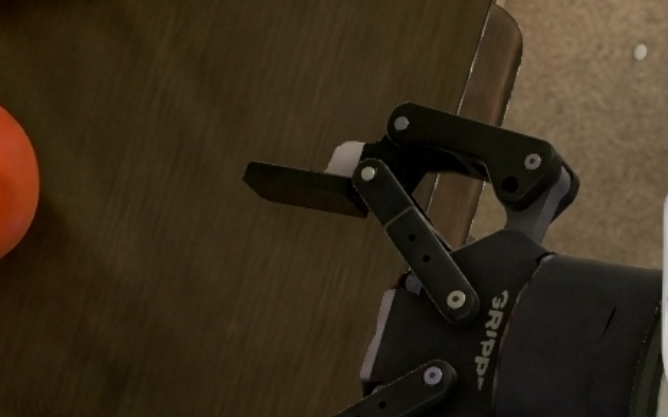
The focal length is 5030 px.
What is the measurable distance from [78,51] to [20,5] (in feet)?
0.08

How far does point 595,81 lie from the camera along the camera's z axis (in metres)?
3.16

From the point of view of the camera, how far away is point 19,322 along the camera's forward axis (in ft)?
5.38

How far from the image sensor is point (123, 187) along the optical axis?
65.03 inches

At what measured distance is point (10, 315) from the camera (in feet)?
5.38

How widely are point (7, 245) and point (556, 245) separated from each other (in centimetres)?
153.5

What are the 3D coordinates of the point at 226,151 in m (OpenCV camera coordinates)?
(-0.035, -0.019, 1.656)

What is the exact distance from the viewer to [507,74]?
6.660ft

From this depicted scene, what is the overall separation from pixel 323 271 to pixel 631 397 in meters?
0.18

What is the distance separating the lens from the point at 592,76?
3.16m

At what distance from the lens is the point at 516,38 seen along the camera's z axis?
80.08 inches

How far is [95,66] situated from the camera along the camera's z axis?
1663 millimetres

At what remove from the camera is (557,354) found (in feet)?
4.94

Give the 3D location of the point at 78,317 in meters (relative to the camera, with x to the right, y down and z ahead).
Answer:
(-0.083, 0.035, 1.640)

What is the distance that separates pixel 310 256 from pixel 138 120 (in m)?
0.07

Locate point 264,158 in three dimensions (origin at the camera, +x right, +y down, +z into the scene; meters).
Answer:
(-0.023, -0.016, 1.655)
